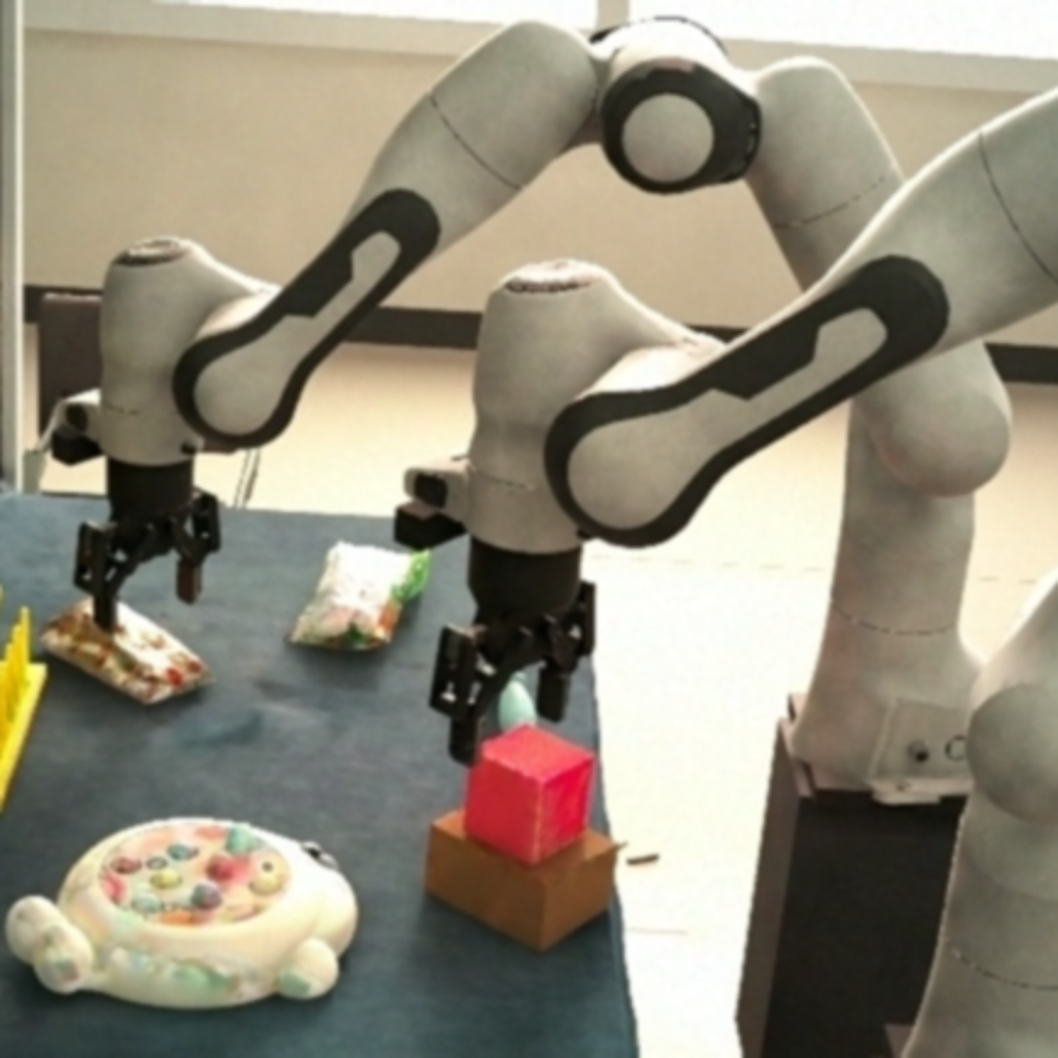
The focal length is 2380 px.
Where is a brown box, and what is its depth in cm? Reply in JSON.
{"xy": [564, 902], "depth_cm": 178.0}
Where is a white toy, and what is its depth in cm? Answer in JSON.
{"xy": [275, 904], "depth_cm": 172.5}
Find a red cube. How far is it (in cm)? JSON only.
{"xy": [532, 775], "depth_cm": 175.3}
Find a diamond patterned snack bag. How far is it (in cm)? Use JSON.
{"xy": [113, 660], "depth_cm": 208.3}
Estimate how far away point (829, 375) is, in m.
1.347
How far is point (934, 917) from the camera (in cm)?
206.9
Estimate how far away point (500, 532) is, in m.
1.526
